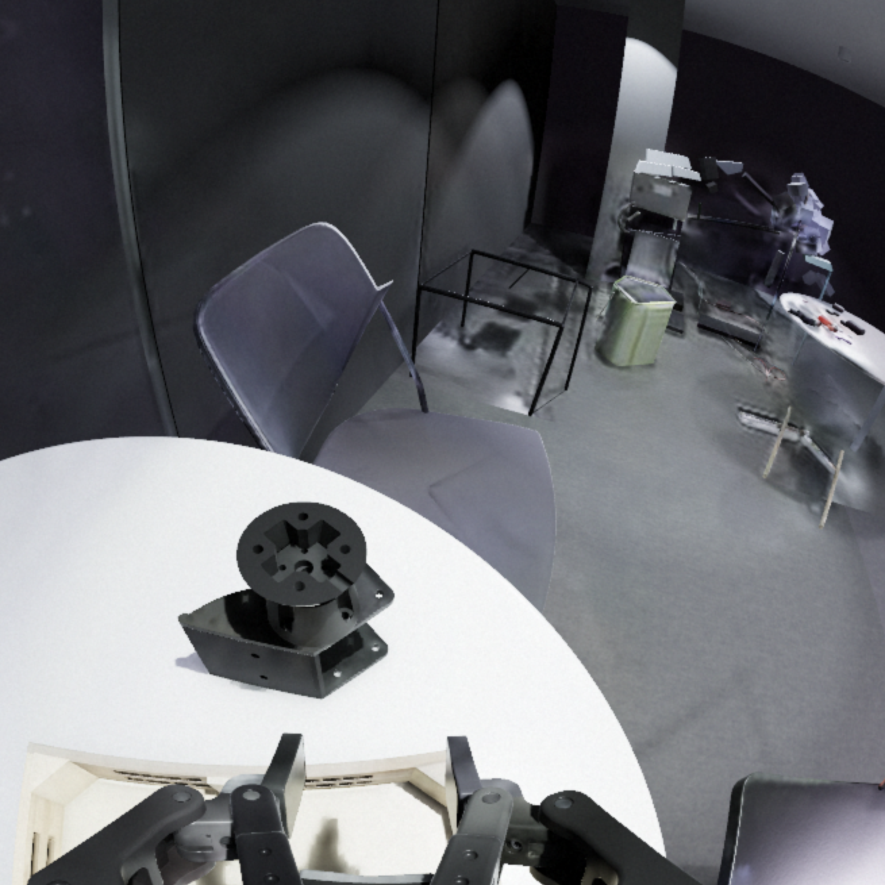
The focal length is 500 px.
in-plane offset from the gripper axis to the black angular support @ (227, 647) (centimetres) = 10.2 left; 1.8 down
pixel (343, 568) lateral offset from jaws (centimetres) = 1.9 left
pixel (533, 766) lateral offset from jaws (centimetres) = 11.2 right
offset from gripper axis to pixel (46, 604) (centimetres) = 31.2 left; 3.1 down
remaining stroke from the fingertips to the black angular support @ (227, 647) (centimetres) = 15.6
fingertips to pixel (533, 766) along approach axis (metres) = 0.161
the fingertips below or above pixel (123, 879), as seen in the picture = above
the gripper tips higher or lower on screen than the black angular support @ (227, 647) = lower
